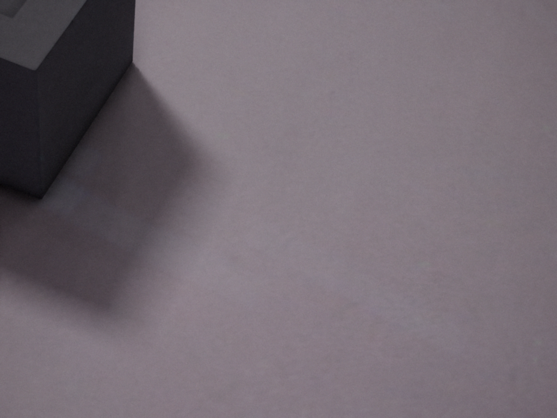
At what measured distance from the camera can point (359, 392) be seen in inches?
18.78

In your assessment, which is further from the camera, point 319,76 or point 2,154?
point 319,76

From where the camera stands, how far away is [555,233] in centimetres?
53.7

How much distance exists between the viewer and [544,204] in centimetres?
54.6

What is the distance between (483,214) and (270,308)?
0.110 meters

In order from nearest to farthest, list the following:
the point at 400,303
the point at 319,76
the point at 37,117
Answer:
1. the point at 37,117
2. the point at 400,303
3. the point at 319,76

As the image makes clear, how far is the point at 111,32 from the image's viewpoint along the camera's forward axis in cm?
51.7

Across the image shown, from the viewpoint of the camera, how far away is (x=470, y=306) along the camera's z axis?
508 mm

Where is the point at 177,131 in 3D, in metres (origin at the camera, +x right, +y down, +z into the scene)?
(-0.045, -0.034, 0.543)

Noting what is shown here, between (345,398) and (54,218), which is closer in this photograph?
(345,398)

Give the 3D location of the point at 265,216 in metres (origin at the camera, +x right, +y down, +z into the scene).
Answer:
(-0.005, 0.003, 0.522)

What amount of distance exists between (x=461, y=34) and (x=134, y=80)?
6.51 inches

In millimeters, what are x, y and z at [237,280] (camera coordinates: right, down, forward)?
(-17, 29, 501)

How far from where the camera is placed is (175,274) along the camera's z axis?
19.62 inches

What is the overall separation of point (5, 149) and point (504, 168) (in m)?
0.222

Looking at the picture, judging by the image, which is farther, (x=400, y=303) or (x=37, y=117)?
(x=400, y=303)

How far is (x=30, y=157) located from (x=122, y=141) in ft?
0.182

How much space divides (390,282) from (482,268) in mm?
42

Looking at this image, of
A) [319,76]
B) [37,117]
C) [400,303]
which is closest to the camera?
[37,117]

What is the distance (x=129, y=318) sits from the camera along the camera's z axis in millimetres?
483

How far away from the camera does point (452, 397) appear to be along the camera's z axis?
48.1 centimetres

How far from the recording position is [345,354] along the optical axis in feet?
1.596

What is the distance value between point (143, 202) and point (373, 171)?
0.104 meters
